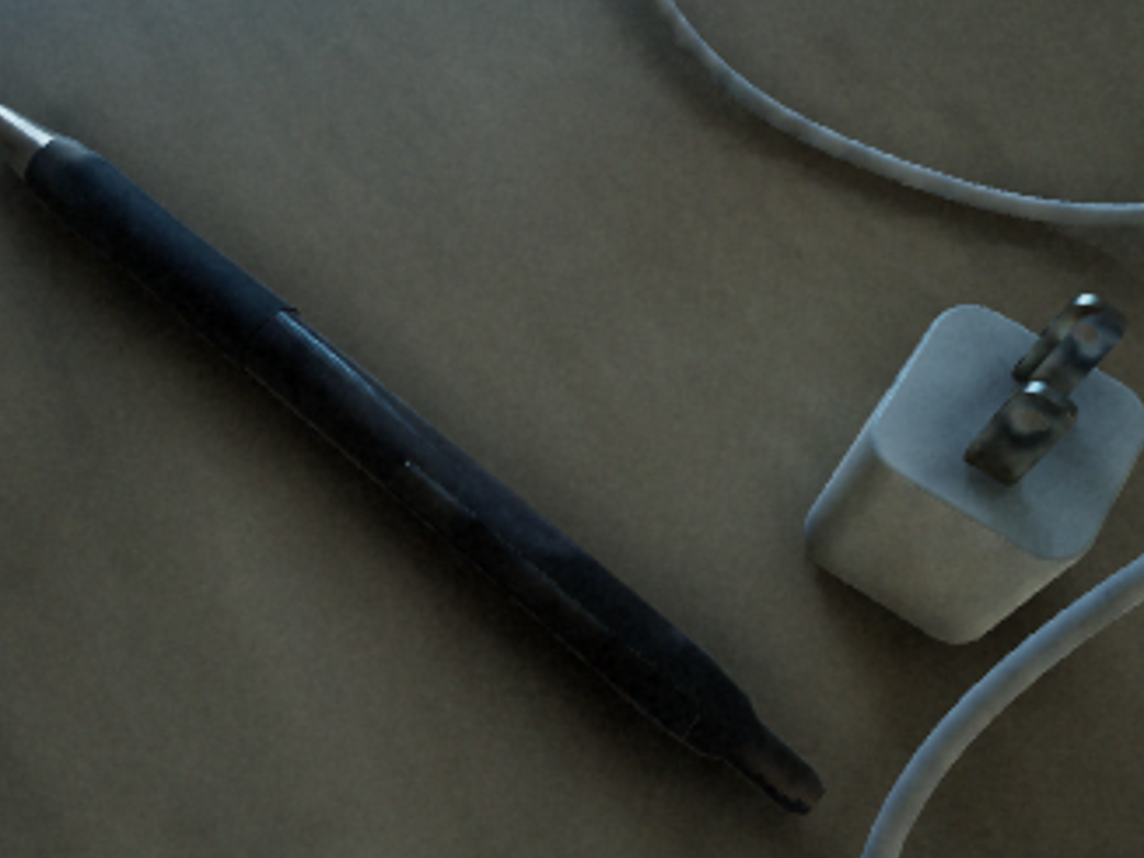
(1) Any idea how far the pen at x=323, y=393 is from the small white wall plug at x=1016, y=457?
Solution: Approx. 3.2 inches
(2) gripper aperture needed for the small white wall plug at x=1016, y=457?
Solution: Approx. 1.0 inches
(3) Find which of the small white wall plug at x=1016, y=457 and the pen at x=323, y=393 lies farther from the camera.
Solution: The pen
